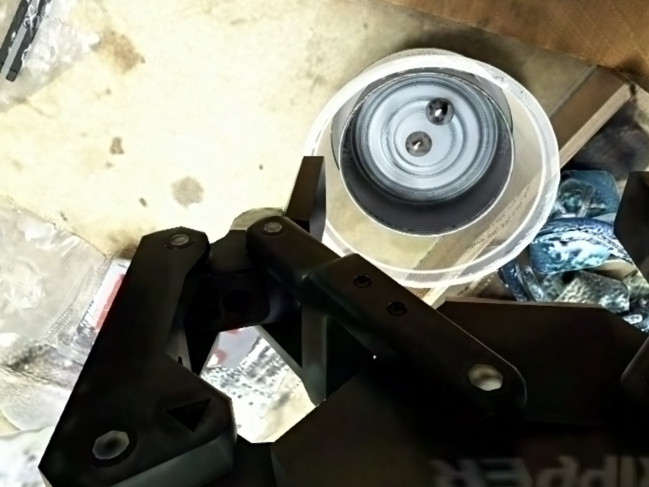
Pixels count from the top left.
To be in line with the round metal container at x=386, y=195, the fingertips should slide 2.3 cm left.
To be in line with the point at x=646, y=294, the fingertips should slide 13.8 cm right.
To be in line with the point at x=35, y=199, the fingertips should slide 23.8 cm left.
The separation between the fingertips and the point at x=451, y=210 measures 12.8 cm.
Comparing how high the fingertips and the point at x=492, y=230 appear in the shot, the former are higher.
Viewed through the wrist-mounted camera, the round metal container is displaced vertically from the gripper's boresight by 7.3 cm down.
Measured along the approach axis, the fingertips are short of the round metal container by 11.6 cm.
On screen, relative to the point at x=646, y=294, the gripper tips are higher.
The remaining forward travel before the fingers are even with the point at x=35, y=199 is 12.7 cm.
